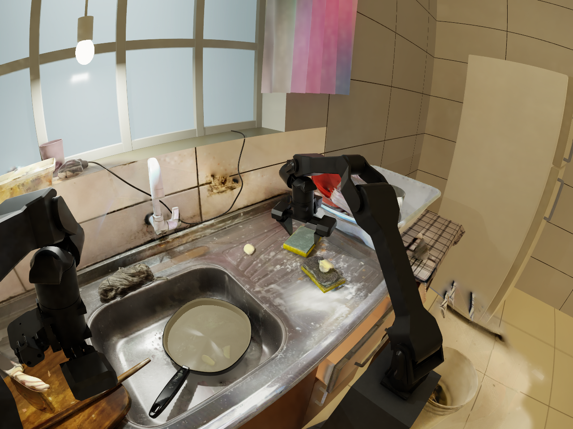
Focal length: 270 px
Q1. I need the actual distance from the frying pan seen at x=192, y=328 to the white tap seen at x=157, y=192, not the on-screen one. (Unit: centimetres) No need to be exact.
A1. 38

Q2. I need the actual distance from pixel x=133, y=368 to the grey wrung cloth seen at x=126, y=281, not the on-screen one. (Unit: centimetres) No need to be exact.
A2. 24

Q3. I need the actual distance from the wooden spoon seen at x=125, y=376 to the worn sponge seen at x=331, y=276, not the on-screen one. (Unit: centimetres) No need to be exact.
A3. 54

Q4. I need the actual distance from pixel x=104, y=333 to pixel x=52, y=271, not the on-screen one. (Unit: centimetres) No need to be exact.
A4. 49

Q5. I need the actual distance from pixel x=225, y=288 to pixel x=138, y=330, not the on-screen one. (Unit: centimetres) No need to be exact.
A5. 28

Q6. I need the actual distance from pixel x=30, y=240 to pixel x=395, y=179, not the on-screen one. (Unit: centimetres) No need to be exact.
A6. 128

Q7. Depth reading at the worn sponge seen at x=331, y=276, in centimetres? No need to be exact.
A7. 69

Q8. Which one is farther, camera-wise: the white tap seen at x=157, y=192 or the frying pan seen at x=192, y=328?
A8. frying pan

